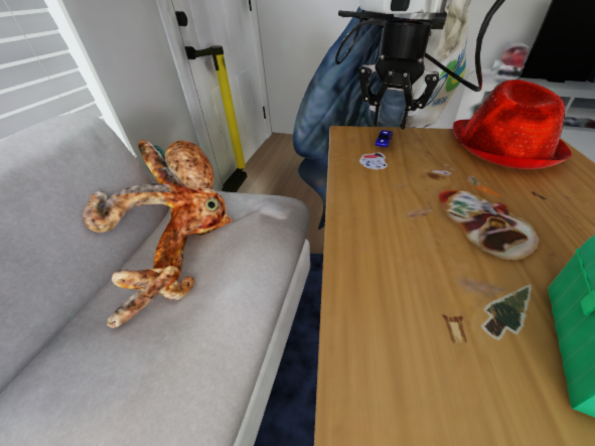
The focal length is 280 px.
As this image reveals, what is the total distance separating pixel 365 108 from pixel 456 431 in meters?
0.678

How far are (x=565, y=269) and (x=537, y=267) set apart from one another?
0.166 ft

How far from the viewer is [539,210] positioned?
383 mm

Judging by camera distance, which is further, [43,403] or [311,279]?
[311,279]

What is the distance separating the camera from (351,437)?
0.700 ft

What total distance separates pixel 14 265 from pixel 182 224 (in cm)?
38.2

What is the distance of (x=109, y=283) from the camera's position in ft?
3.021

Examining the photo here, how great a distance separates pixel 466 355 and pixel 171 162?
1131 millimetres

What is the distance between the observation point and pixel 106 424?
0.654 metres

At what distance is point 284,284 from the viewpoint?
919 millimetres

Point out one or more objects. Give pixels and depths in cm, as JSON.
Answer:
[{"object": "small dark cutout", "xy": [500, 234], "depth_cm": 34.7}, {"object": "red hat", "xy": [526, 142], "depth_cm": 44.6}, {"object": "small white cutout", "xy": [464, 205], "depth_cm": 39.4}]

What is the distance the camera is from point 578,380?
207mm

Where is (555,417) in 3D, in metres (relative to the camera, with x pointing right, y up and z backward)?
(0.205, -0.154, -0.206)

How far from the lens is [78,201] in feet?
2.803

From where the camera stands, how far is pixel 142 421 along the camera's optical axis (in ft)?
2.126

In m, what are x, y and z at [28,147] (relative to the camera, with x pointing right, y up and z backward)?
(-0.664, 0.191, -0.793)

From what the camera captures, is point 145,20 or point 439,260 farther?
point 145,20

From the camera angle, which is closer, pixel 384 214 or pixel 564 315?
pixel 564 315
